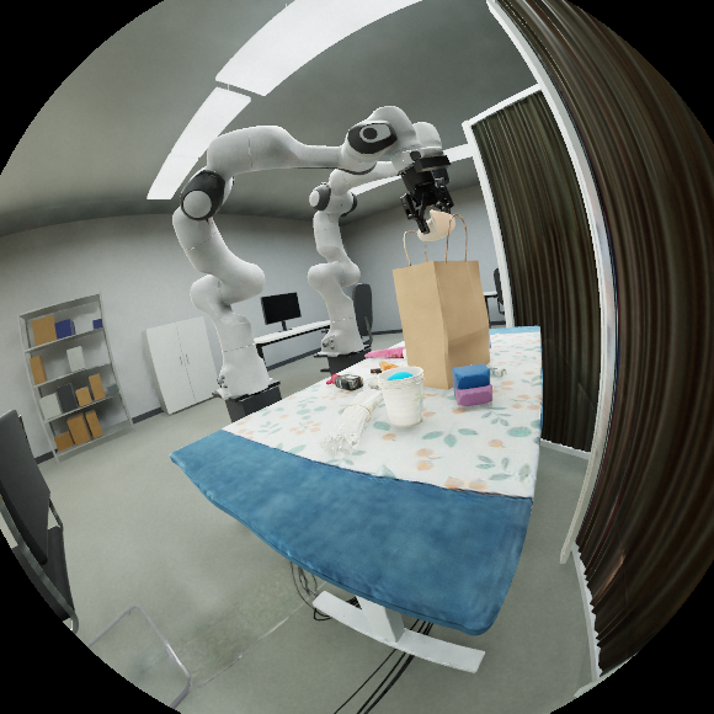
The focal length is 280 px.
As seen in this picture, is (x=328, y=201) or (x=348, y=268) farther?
(x=348, y=268)

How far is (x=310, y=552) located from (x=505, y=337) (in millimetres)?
935

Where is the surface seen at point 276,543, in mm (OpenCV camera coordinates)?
(-81, 186, 228)

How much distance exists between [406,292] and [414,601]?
1.768 feet

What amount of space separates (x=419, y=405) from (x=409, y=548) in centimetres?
24.9

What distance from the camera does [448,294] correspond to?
0.542 meters

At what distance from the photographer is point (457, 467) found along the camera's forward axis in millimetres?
301

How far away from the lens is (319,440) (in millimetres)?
446

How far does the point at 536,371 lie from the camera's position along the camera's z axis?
0.532 meters

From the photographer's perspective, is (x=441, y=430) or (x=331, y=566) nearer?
(x=331, y=566)

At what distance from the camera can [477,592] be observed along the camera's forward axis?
0.453 ft

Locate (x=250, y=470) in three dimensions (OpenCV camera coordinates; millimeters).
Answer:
(-160, 171, 375)

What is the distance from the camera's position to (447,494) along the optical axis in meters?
0.260

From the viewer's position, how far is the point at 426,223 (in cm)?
58.2

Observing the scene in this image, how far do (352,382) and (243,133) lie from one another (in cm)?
62.7

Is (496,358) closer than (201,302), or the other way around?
(496,358)

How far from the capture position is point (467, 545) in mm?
186
